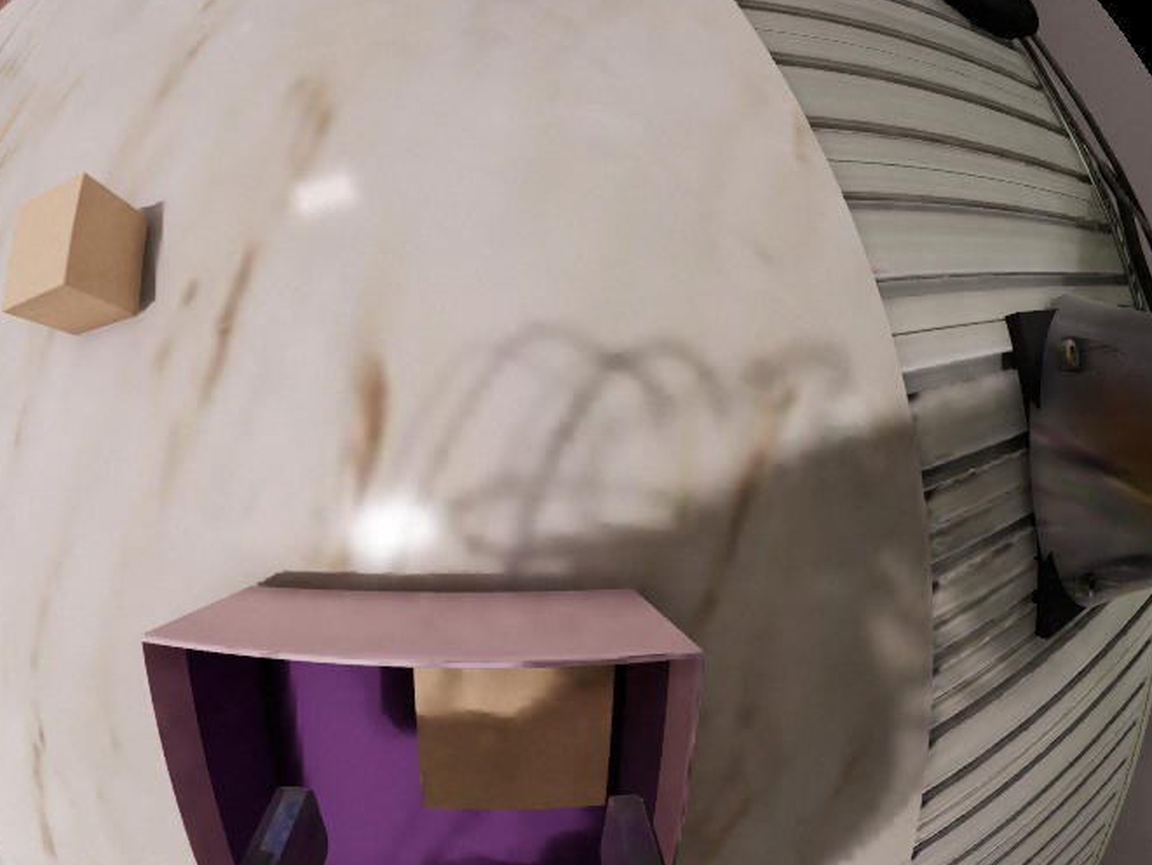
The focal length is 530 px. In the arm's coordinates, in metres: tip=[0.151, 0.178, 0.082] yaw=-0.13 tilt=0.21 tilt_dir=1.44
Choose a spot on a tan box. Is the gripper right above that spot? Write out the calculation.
Tan box: pixel (101, 262)
Spot straight below the gripper: (468, 747)
Error right in the image: about -0.147 m
Error up in the image: about 0.155 m
Image right, in the arm's axes = (cos(yaw), sin(yaw)) = (cos(-0.13), sin(-0.13)) = (0.992, -0.130)
Image up, in the arm's axes = (-sin(yaw), cos(yaw)) = (0.130, 0.992)
Move = error right * image right + error up * image up = -0.147 * (0.992, -0.130) + 0.155 * (0.130, 0.992) = (-0.126, 0.173) m
Goal = tip + move = (0.151, 0.178) + (-0.126, 0.173) = (0.025, 0.351) m
Length of the move = sqrt((-0.126)^2 + 0.173^2) = 0.214 m
Lined up (within 0.02 m)? 0.214 >= 0.02, so no
